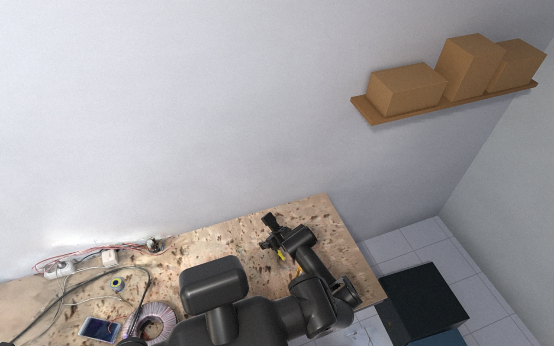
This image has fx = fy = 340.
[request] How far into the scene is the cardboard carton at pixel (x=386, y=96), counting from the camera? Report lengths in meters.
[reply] About 1.27 m.
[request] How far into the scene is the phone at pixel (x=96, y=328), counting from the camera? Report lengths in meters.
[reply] About 1.34 m.
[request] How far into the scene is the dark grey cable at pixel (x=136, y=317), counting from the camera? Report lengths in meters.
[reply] About 1.29 m.
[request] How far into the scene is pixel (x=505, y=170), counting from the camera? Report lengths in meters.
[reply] About 1.99 m.
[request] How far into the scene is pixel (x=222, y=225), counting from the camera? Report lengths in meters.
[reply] About 1.69 m.
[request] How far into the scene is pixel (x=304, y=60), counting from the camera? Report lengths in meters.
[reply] About 1.19 m.
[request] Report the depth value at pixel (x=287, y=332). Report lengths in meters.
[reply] Somewhere near 0.80 m.
